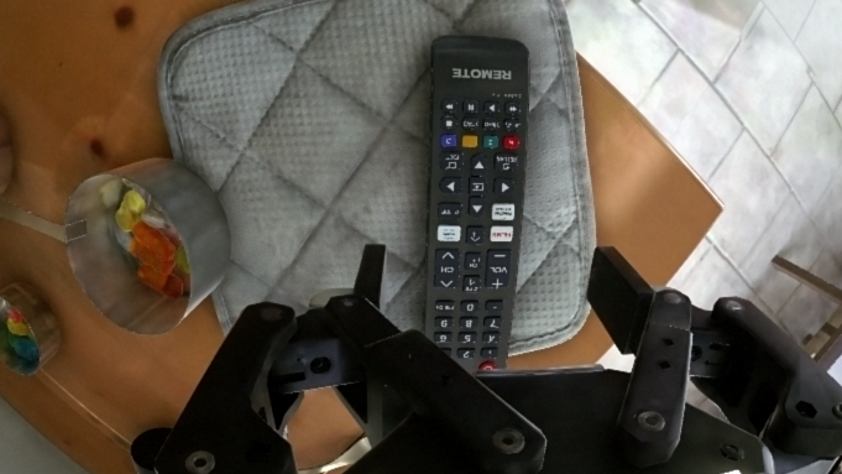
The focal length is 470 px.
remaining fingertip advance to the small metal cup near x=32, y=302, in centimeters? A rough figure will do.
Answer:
~5 cm.
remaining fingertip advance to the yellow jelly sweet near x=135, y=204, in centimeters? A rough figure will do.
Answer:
~6 cm.
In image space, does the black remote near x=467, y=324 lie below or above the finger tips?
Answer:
Below.
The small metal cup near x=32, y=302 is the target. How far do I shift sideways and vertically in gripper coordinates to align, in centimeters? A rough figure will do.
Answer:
28 cm left; 7 cm down.
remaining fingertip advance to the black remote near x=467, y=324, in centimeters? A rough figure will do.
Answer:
~4 cm.
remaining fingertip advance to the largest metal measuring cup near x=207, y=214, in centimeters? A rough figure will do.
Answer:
~4 cm.
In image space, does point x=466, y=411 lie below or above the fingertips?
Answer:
Below.
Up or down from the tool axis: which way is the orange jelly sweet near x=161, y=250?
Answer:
Down.
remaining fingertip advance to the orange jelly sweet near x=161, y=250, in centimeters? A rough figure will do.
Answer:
~6 cm.
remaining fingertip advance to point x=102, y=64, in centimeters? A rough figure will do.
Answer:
~8 cm.
